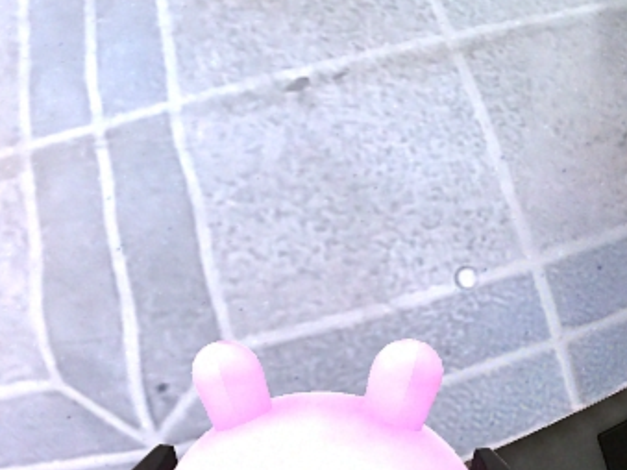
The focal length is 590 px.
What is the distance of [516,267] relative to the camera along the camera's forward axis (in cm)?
19.5

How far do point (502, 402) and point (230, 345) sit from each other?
0.417 ft

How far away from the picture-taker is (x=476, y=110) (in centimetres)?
20.7

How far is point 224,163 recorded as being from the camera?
0.674 ft

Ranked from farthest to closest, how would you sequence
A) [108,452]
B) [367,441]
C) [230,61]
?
[230,61], [108,452], [367,441]

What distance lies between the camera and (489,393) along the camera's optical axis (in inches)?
7.37

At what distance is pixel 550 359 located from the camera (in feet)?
0.620

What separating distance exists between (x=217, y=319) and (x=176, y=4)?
0.409 ft

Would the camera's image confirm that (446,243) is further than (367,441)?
Yes

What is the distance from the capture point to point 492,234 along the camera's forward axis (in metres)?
0.197

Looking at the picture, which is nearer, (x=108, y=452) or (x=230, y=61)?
(x=108, y=452)

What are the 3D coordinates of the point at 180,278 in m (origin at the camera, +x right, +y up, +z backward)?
(-0.045, -0.015, -0.197)

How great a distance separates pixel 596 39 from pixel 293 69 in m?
0.124

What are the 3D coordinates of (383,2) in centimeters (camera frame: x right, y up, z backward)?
(2.7, 9.1, -21.9)

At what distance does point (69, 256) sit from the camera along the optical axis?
0.658ft

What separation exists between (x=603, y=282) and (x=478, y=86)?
0.281 ft

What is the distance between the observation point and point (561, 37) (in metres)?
0.213

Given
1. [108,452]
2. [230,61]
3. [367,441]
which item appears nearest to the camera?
[367,441]

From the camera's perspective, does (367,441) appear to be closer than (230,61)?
Yes

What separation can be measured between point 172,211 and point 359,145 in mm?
69

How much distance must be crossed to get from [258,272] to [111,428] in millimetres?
74

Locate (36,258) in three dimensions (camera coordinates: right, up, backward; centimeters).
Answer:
(-10.1, -1.0, -20.1)

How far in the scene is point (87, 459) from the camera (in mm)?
185
